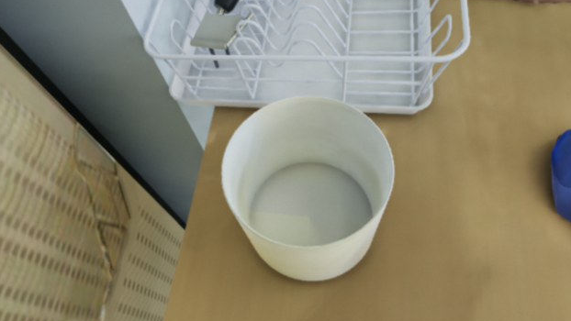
I'd like the distance from the camera to the white wire dish rack near (x=463, y=45). (in mm) Reply in plain English.
It's about 366 millimetres away.
Does the camera see pixel (x=270, y=99) from a shorter distance than pixel (x=469, y=253)? Answer yes or no.
No
Tell me: the white bucket near (x=306, y=204) or pixel (x=173, y=141), which is nearer the camera? Reply in plain English.
The white bucket near (x=306, y=204) is in front.
Find the distance between pixel (x=74, y=35) and the camera. (in mm) Reply in plain English.
424 millimetres or so.
Along the viewing direction, how far away is pixel (x=541, y=173) (mm)? Reply in plain English.
Roughly 432 millimetres.
Give me the range from the camera to pixel (x=342, y=48). (in mm) Reply in plain English.
It's roughly 523 millimetres from the lens.
Say the depth of pixel (x=198, y=238). (in mm) Reply in plain English.
Roughly 426 millimetres.
Find the real distance, not the image one, between the white wire dish rack near (x=463, y=45) and the white bucket near (x=306, y=204). (in mm) Reply in plain English.
About 204 millimetres, straight-line.
